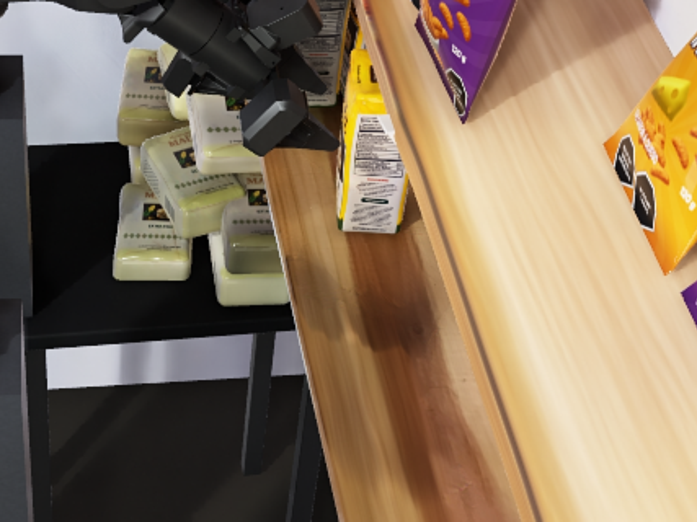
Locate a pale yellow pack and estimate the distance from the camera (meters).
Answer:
[183,183], 2.048 meters

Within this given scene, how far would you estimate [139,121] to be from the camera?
217.5 cm

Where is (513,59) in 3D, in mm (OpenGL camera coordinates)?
(144, 176, -1280)

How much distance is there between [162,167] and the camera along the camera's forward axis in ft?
6.796

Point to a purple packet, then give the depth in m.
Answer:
(470,36), 1.157 m

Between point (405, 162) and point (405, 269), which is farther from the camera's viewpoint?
point (405, 269)

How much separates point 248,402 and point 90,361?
402 mm

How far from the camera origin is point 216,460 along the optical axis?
9.561 feet

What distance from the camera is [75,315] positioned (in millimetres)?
2031

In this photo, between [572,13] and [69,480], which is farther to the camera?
[69,480]

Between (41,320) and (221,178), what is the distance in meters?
0.317

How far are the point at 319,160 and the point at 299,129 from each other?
496mm

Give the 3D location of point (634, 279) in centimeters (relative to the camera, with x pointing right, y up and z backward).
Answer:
(21.3, -1.4, -109.0)

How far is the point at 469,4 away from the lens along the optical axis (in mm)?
1149

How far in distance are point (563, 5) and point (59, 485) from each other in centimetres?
178.8

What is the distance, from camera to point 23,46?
97.38 inches

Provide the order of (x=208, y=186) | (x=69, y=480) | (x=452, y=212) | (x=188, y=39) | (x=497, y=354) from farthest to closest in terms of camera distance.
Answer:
(x=69, y=480) > (x=208, y=186) > (x=188, y=39) > (x=452, y=212) > (x=497, y=354)

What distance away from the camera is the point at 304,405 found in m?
2.247

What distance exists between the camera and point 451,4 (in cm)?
116.9
